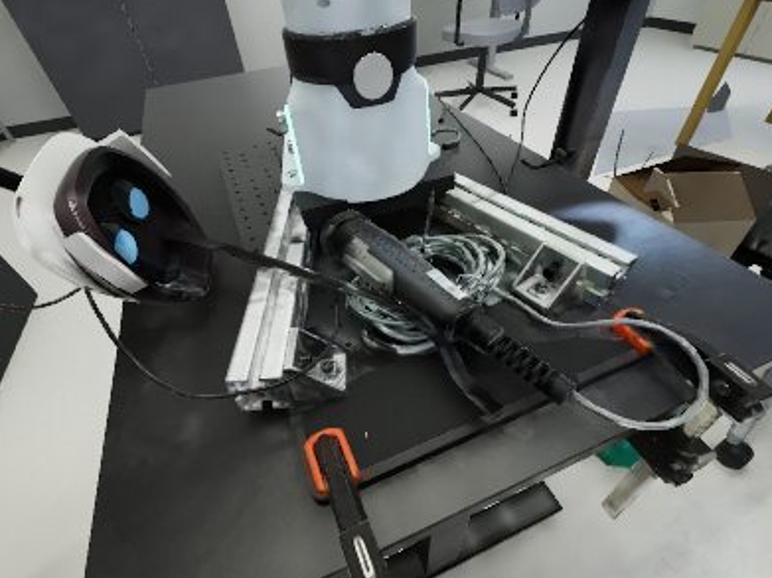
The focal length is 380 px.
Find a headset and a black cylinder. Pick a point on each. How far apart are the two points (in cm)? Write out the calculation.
Headset: pixel (95, 233), depth ≈ 27.9 cm
Black cylinder: pixel (441, 304), depth ≈ 29.5 cm
Offset in the image plane ≈ 26.2 cm
Depth offset = 29.5 - 27.9 = 1.6 cm
Straight-line distance = √(offset in the image plane² + depth offset²) = √(26.2² + 1.6²) = 26.2 cm
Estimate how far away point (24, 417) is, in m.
1.142
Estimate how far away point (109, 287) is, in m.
0.303
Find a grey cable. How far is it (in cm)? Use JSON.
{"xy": [472, 289], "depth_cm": 33.1}
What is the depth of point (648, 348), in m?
0.292
